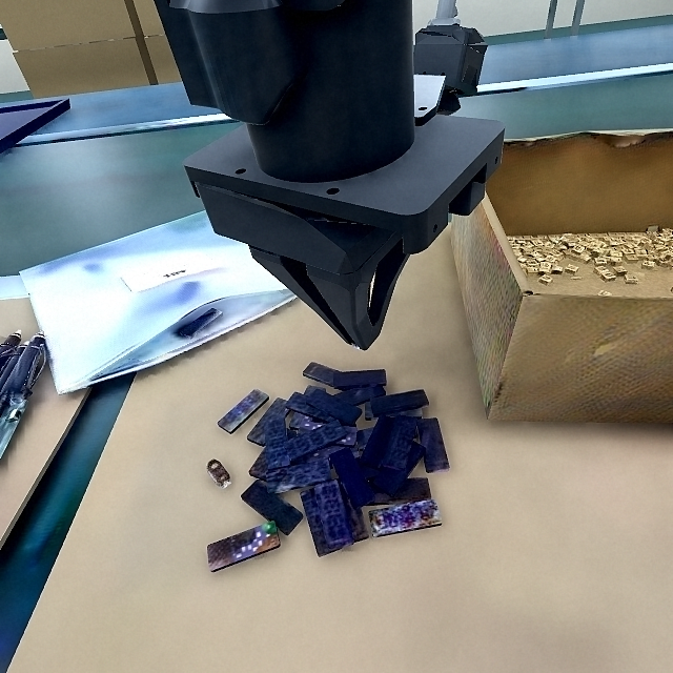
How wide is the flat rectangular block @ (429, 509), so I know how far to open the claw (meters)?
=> About 0.010m
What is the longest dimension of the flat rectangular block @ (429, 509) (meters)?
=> About 0.028m
